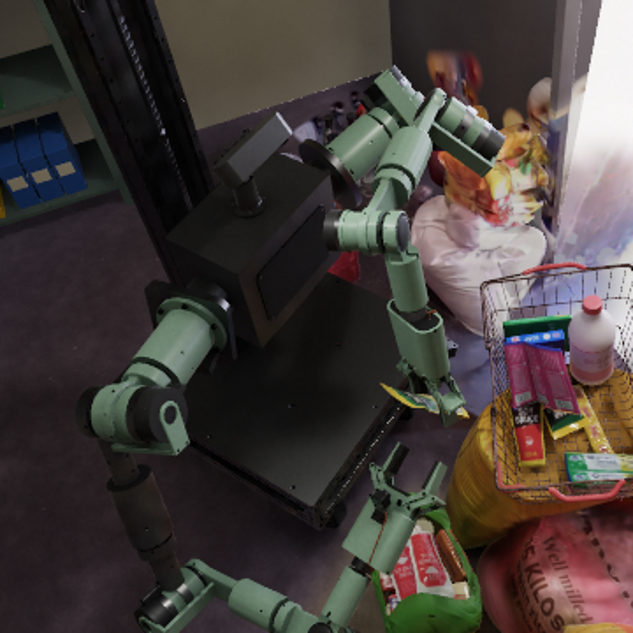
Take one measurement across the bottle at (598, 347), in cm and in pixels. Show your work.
Actual size ≈ 8.7 cm
Endpoints: (570, 347), (615, 347)
Apparent size = 615 - 570 = 45 px
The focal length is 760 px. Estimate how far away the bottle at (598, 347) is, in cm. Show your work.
Depth = focal length × actual size / apparent size = 760 × 8.7 / 45 = 146.9 cm
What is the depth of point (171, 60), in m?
1.279
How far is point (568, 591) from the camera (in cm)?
144.5
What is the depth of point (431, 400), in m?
1.170
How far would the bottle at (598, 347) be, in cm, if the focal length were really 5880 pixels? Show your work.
Depth = focal length × actual size / apparent size = 5880 × 8.7 / 45 = 1136.8 cm
